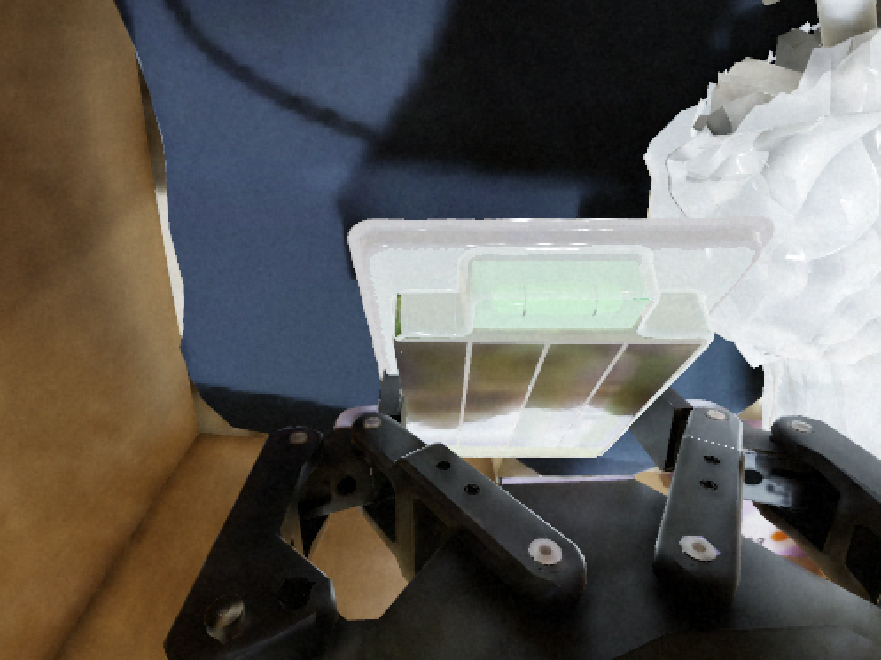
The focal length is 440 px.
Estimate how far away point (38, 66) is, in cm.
14.3
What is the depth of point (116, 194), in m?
0.187
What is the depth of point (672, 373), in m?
0.120
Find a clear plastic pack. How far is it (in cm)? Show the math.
Pixel: (520, 337)
Opposite edges: (372, 339), (714, 336)
Apparent size = sqrt((714 - 372)^2 + (339 - 336)^2) = 342 px
True size ≈ 8.9 cm
Depth = focal length * true size / apparent size = 440 * 8.9 / 342 = 11.5 cm
